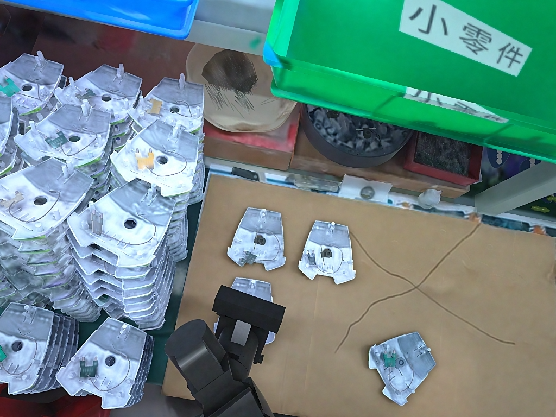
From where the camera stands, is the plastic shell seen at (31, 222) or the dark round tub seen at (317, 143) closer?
the plastic shell
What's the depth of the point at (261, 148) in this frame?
~70.0 cm
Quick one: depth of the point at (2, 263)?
~49.7 cm
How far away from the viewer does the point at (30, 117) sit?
~58.1 cm
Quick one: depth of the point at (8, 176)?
~45.3 cm
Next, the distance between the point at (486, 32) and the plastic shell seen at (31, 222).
~55.6 cm
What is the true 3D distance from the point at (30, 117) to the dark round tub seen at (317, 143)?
~45.8 cm
